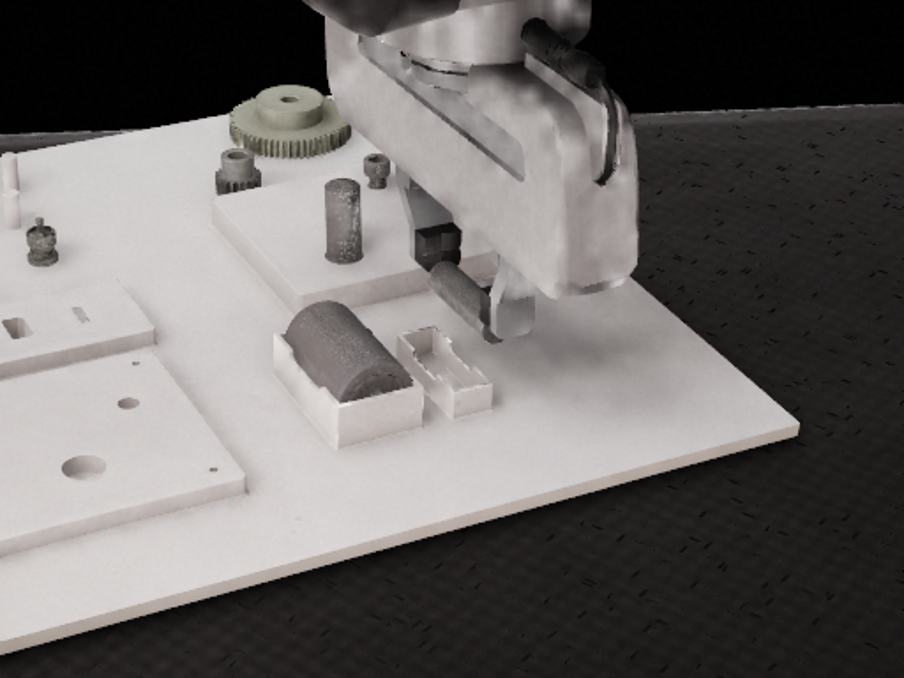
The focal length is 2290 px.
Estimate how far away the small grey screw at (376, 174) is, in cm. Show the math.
Real size ≈ 1.7 cm
Edges: (376, 154), (376, 190)
Apparent size = 190 - 154 = 36 px
Distance from the camera = focal length · real size / apparent size = 2290 · 1.7 / 36 = 108.1 cm
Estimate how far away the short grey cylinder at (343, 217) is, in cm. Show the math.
Real size ≈ 3.9 cm
Edges: (343, 178), (343, 264)
Apparent size = 264 - 178 = 86 px
Distance from the camera = focal length · real size / apparent size = 2290 · 3.9 / 86 = 103.8 cm
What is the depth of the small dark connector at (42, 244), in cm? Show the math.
Real size ≈ 2.3 cm
Edges: (42, 217), (42, 266)
Apparent size = 266 - 217 = 49 px
Distance from the camera = focal length · real size / apparent size = 2290 · 2.3 / 49 = 107.5 cm
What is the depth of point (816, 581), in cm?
86.0
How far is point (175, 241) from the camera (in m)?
1.075
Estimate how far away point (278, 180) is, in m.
1.131
